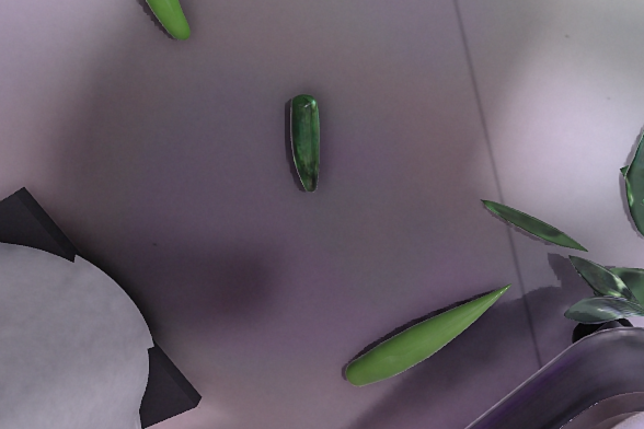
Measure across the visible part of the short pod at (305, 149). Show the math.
True span ≈ 5.1 cm
Edge pixels: (305, 94), (305, 189)
Span in pixels = 189 − 94 = 95 px
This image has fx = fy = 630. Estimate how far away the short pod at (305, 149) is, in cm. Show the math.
Distance from the camera = focal length × true span ÷ span in pixels = 630 × 5.1 ÷ 95 = 33.8 cm
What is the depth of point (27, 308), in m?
0.34
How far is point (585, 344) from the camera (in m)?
0.28
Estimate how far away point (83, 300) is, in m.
0.35
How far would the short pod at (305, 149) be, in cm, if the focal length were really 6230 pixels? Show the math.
Distance from the camera = focal length × true span ÷ span in pixels = 6230 × 5.1 ÷ 95 = 334.5 cm
